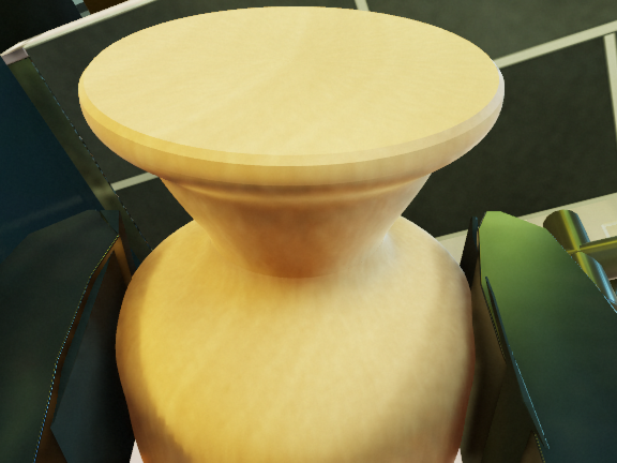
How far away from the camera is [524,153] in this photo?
179 millimetres

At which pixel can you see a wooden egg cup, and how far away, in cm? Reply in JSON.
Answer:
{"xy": [314, 270], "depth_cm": 6.5}

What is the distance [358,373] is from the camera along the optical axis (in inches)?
2.52

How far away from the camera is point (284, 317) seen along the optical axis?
6.6 centimetres

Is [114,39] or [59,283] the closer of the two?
[59,283]

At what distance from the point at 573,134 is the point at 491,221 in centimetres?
11.1

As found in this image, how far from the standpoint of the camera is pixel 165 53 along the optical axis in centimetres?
6.5

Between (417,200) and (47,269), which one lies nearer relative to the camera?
(47,269)

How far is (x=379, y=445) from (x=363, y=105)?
0.113ft

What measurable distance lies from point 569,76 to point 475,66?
0.119m

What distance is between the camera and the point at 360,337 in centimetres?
6.6

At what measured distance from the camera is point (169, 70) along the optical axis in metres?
0.061

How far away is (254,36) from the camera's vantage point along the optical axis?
0.227 feet

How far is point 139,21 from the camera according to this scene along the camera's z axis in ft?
0.556

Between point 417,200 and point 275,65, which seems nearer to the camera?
point 275,65

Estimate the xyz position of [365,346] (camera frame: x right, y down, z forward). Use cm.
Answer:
(0.6, 1.2, 6.6)

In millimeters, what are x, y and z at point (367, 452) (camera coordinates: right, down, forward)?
(6, 23, 64)
